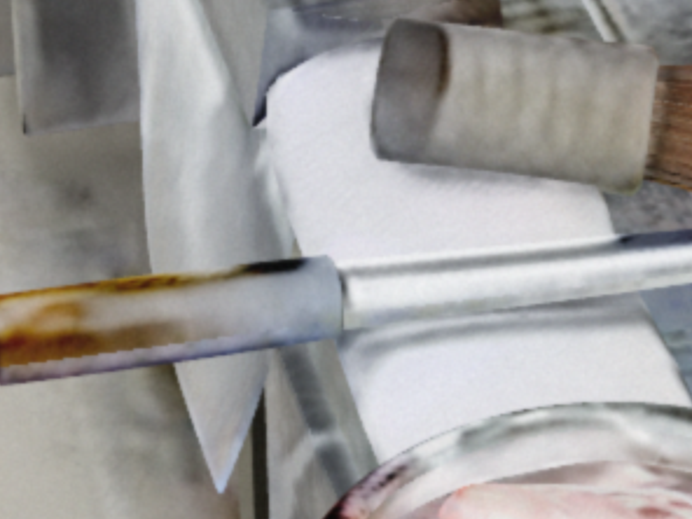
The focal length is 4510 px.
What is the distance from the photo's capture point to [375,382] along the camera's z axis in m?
1.37

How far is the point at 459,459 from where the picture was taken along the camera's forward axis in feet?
4.11

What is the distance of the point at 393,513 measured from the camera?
1.24 meters

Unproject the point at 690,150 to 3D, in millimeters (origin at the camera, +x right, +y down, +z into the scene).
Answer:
(110, -35, 1445)

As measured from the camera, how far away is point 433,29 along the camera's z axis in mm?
1449

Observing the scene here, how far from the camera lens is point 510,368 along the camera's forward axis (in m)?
1.36

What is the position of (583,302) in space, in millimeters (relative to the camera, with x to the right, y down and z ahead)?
(73, 13, 1389)

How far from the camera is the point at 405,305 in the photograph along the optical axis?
4.504ft

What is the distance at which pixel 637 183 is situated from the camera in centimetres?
144.7

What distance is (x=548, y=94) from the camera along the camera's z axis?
143.6cm

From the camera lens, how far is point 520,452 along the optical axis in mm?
1259

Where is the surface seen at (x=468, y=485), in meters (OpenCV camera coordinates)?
(0.033, 0.061, 1.223)
